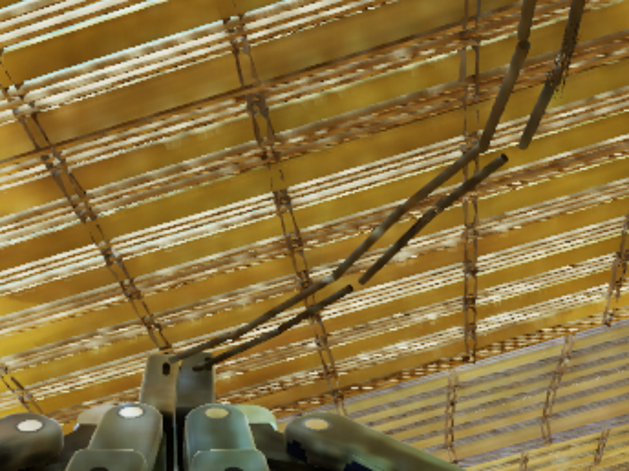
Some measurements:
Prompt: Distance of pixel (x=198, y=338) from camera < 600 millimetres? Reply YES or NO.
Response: YES

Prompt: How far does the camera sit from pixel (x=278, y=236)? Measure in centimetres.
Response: 22.8 centimetres

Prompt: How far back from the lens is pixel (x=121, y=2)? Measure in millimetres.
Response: 157 millimetres

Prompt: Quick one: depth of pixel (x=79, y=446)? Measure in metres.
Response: 0.146 metres

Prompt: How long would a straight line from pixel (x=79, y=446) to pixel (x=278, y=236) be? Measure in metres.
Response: 0.097 metres

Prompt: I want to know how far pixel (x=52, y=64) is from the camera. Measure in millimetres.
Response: 163 millimetres

